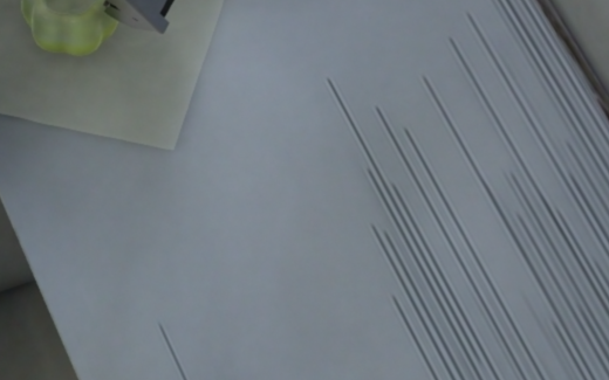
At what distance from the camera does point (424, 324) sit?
128.0cm

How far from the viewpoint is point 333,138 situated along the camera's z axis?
1343 mm

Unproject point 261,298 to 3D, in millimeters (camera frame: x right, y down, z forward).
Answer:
(-23, 59, 1285)

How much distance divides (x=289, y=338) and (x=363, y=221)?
0.09 meters

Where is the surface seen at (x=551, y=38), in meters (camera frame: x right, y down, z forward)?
(0.144, -0.089, 1.387)

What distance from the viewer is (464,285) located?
1.29 meters

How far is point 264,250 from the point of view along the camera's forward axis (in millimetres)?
1301

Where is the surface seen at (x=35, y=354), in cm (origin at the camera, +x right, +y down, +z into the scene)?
(-16.2, 10.0, 143.8)

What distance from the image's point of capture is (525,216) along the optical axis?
1.32 m

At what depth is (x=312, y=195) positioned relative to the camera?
132.1 centimetres

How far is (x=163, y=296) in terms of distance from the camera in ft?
4.21

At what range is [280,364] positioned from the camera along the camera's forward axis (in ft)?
4.14

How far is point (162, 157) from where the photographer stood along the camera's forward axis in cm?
133.1

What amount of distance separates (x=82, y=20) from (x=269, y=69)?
0.367 feet

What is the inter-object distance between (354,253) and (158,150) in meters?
0.13
